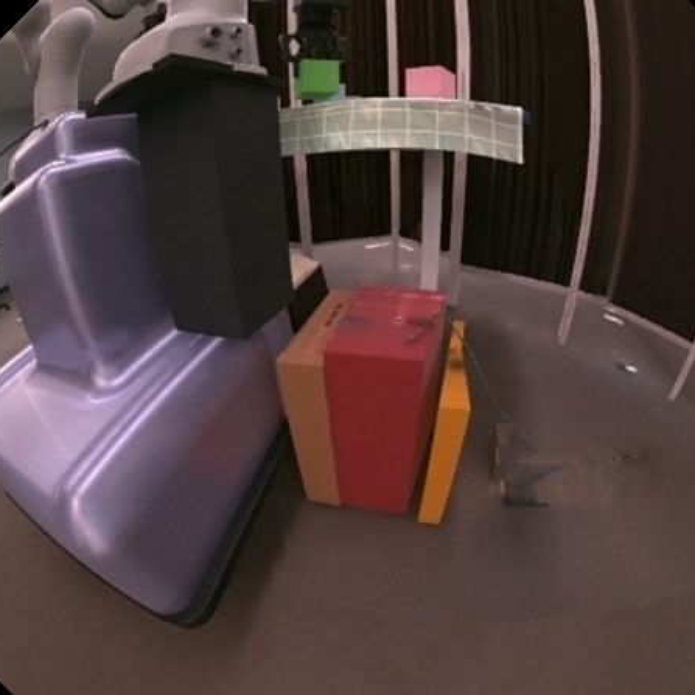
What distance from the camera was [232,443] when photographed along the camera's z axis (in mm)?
435

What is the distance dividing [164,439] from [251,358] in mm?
195

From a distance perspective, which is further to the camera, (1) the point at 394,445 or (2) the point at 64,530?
(1) the point at 394,445

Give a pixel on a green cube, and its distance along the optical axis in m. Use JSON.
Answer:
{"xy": [327, 72], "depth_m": 0.477}

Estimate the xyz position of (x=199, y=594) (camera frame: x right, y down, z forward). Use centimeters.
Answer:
(-19.7, 31.6, 32.0)

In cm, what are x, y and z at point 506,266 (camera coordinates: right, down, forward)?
(62.3, -32.6, 119.5)

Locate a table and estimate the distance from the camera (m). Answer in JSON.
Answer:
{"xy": [317, 123], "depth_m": 0.495}

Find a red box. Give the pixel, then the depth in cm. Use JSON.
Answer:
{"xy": [370, 406], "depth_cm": 47.5}

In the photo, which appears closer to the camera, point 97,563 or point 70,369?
point 97,563

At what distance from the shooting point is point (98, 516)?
0.717 feet

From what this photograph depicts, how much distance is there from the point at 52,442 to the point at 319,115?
63.7cm

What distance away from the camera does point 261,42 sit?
110.3 centimetres

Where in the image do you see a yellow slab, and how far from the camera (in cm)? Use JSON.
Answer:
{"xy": [451, 412], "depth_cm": 42.6}

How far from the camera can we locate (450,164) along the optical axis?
1.187 meters

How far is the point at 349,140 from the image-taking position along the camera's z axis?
19.55 inches

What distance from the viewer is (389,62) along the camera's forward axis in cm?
123.5

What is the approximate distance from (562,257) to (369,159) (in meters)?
1.006

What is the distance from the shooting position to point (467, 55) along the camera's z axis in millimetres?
890

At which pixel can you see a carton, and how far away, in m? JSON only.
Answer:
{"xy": [299, 372], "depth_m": 0.467}

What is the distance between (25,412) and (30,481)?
0.169m

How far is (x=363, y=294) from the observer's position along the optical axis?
0.609 metres
